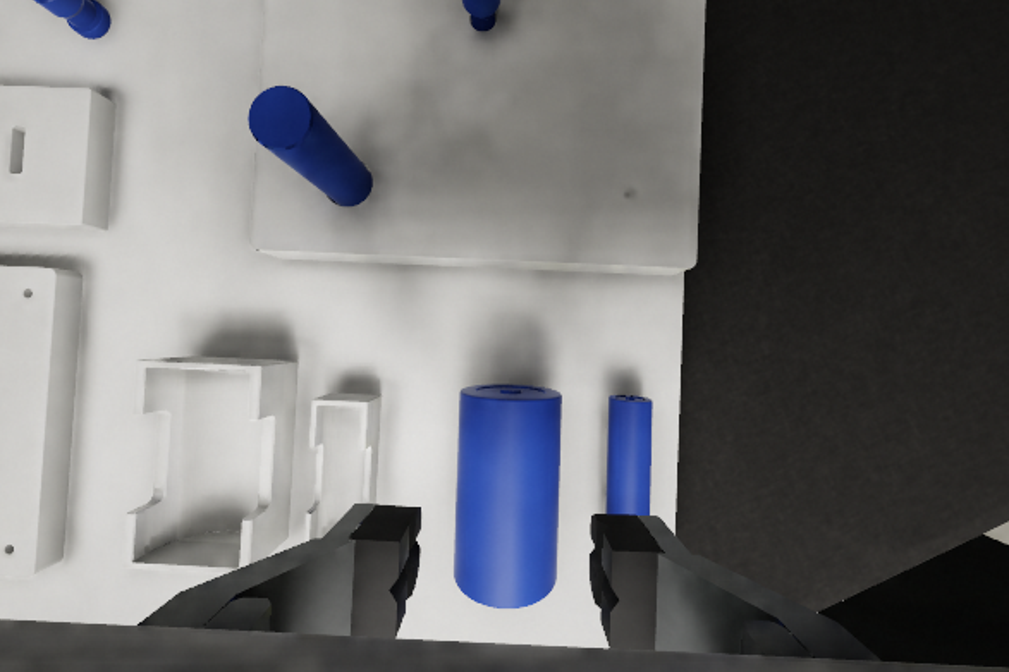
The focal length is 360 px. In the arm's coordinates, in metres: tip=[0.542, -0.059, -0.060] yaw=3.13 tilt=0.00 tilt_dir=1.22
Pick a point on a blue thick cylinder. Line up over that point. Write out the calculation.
Blue thick cylinder: at (511, 547)
Spot straight below the gripper: (505, 506)
Offset right in the image ≈ 0.002 m
Offset up in the image ≈ -0.011 m
Image right, in the arm's axes = (cos(yaw), sin(yaw)) = (cos(3.13), sin(3.13)) = (-1.000, 0.012)
Image up, in the arm's axes = (-sin(yaw), cos(yaw)) = (-0.012, -1.000)
Move = offset right * image right + offset up * image up = 0.002 * (-1.000, 0.012) + (-0.011) * (-0.012, -1.000) = (-0.002, 0.011) m
Target = tip + move = (0.542, -0.059) + (-0.002, 0.011) = (0.540, -0.048) m
Length of the move = sqrt((-0.002)^2 + 0.011^2) = 0.011 m
Lined up to begin with (within 0.02 m)? 0.011 < 0.02, so yes
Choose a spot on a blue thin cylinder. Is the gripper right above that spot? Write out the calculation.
Blue thin cylinder: at (631, 411)
Spot straight below the gripper: (505, 506)
Offset right in the image ≈ 0.041 m
Offset up in the image ≈ 0.024 m
Image right, in the arm's axes = (cos(yaw), sin(yaw)) = (cos(3.13), sin(3.13)) = (-1.000, 0.012)
Image up, in the arm's axes = (-sin(yaw), cos(yaw)) = (-0.012, -1.000)
Move = offset right * image right + offset up * image up = 0.041 * (-1.000, 0.012) + 0.024 * (-0.012, -1.000) = (-0.041, -0.024) m
Target = tip + move = (0.542, -0.059) + (-0.041, -0.024) = (0.501, -0.083) m
Length of the move = sqrt((-0.041)^2 + (-0.024)^2) = 0.048 m
Lined up (within 0.02 m)? 0.048 >= 0.02, so no
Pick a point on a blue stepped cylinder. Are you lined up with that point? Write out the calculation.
Blue stepped cylinder: at (97, 16)
Spot straight below the gripper: (505, 506)
Offset right in the image ≈ -0.159 m
Offset up in the image ≈ 0.160 m
Image right, in the arm's axes = (cos(yaw), sin(yaw)) = (cos(3.13), sin(3.13)) = (-1.000, 0.012)
Image up, in the arm's axes = (-sin(yaw), cos(yaw)) = (-0.012, -1.000)
Move = offset right * image right + offset up * image up = -0.159 * (-1.000, 0.012) + 0.160 * (-0.012, -1.000) = (0.157, -0.162) m
Target = tip + move = (0.542, -0.059) + (0.157, -0.162) = (0.699, -0.221) m
Length of the move = sqrt(0.157^2 + (-0.162)^2) = 0.226 m
Lined up (within 0.02 m)? 0.226 >= 0.02, so no
